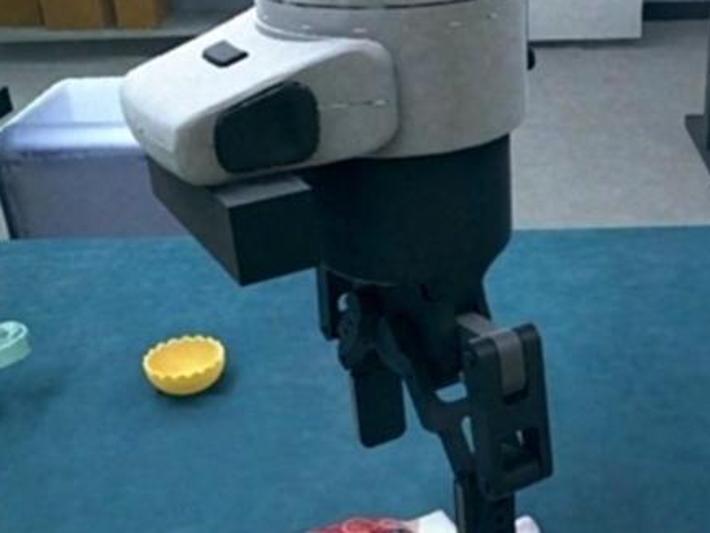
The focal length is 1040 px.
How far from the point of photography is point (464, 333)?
13.97 inches

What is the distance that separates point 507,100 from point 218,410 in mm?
358

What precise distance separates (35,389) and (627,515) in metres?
0.376

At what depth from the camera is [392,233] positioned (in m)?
0.346

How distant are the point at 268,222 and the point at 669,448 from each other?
335mm

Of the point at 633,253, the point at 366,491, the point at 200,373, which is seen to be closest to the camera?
the point at 366,491

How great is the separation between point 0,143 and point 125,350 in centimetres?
42.5

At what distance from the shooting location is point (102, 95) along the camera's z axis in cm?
114.5

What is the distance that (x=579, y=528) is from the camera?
50.6 cm

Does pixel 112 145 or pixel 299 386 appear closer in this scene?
pixel 299 386

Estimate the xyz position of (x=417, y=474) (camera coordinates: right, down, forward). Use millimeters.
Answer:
(34, 112, 561)

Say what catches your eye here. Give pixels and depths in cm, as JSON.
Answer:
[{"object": "yellow scalloped cup", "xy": [189, 355], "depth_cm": 68.4}]

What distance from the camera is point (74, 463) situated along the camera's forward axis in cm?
60.6

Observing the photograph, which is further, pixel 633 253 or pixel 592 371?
pixel 633 253

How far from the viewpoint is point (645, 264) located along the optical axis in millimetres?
758

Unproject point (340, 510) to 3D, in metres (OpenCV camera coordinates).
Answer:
(-0.007, 0.126, 0.542)

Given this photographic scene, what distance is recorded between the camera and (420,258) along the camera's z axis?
34.9 centimetres

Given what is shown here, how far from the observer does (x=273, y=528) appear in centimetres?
53.5
